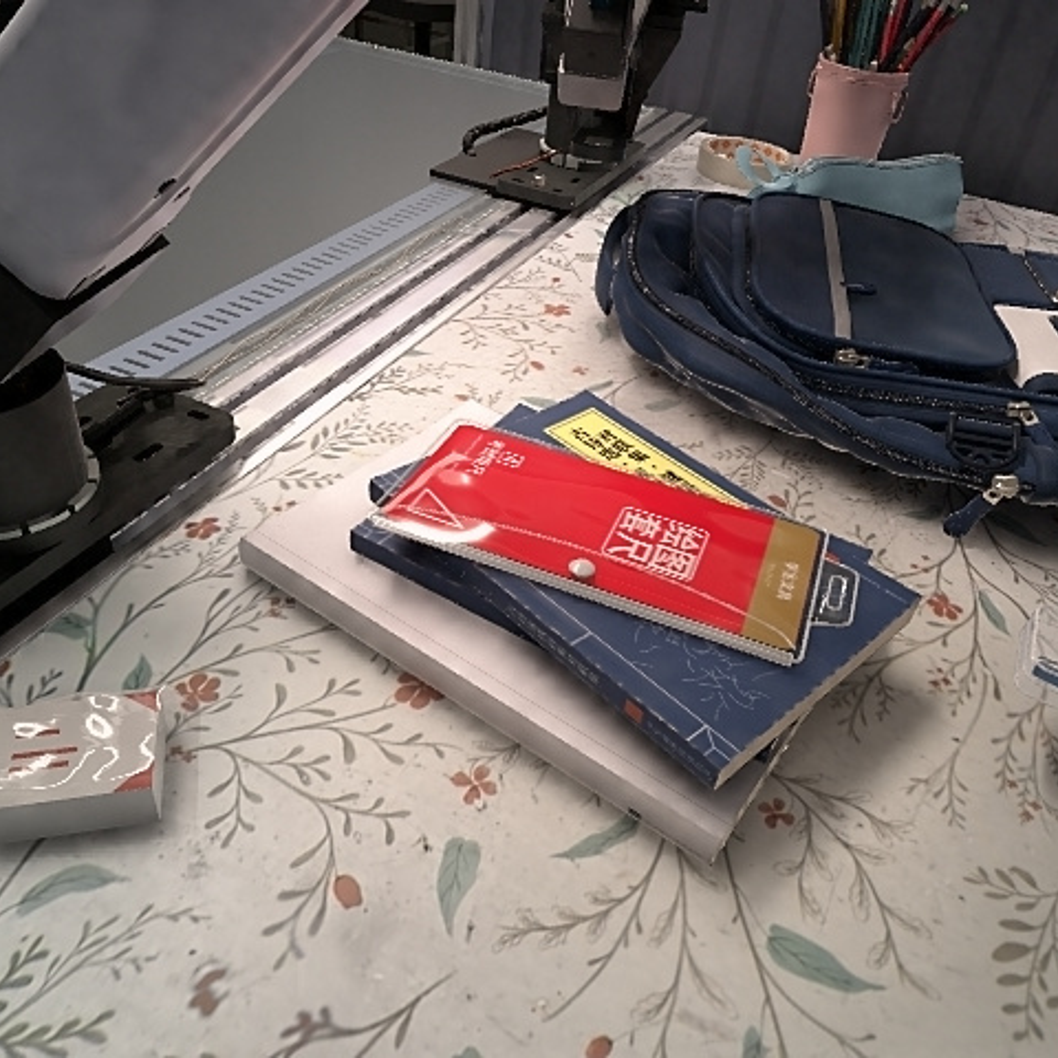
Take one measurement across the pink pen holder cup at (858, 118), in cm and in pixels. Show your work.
Actual span ~ 7.3 cm
Endpoints: (809, 108), (887, 124)
Span in the image = sqrt((887 - 809)**2 + (124 - 108)**2) = 80 px
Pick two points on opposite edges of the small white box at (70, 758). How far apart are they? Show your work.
Actual span ~ 4.9 cm
Endpoints: (61, 696), (84, 850)
Span in the image = sqrt((84 - 61)**2 + (850 - 696)**2) = 156 px
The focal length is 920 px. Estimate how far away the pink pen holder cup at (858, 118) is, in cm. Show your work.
Depth = focal length * actual span / span in the image = 920 * 7.3 / 80 = 84.0 cm
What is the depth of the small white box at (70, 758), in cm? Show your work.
Depth = focal length * actual span / span in the image = 920 * 4.9 / 156 = 28.9 cm
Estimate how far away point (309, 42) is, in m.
0.232
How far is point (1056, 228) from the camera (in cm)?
88.9
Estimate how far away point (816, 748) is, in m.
0.340
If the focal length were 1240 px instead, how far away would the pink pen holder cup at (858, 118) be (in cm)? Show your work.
Depth = focal length * actual span / span in the image = 1240 * 7.3 / 80 = 113.2 cm
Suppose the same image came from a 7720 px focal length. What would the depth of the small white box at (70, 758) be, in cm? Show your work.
Depth = focal length * actual span / span in the image = 7720 * 4.9 / 156 = 242.5 cm
